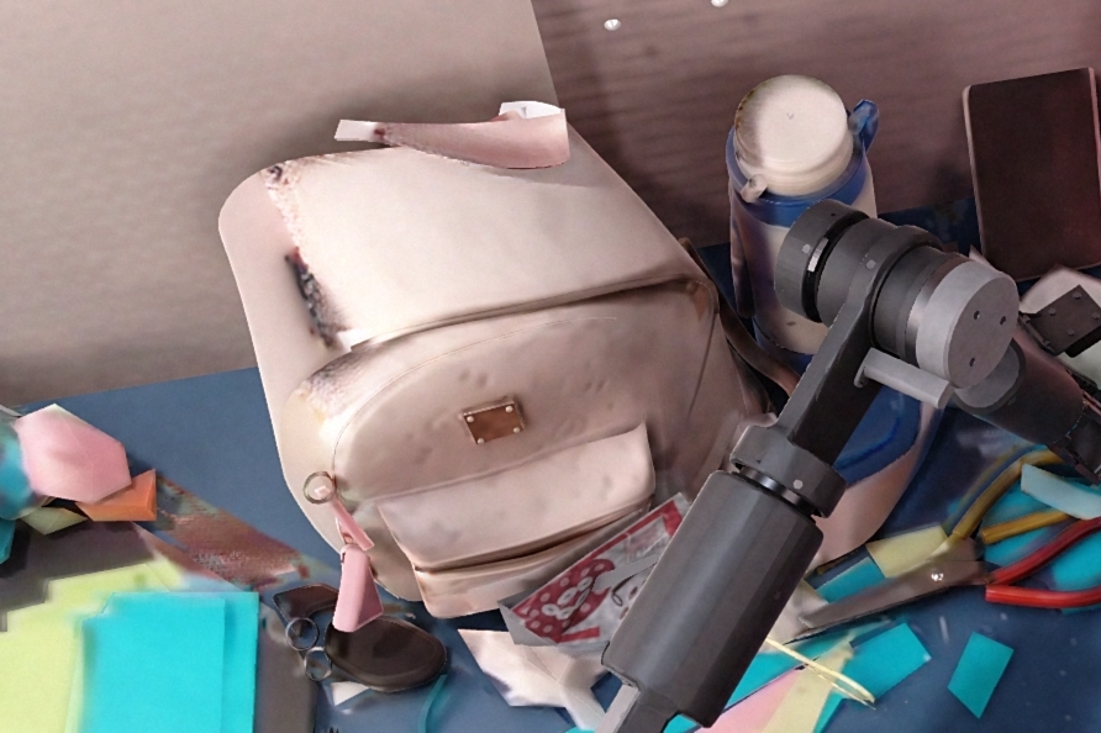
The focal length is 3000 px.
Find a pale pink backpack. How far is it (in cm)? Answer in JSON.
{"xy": [415, 384], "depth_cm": 152.3}
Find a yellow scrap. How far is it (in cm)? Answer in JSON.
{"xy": [795, 711], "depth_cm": 163.1}
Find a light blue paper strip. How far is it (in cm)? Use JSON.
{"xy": [1079, 502], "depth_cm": 166.5}
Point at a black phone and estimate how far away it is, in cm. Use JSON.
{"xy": [1026, 131], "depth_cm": 170.5}
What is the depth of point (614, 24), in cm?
157.9
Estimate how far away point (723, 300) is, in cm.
169.9
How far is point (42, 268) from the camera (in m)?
1.690
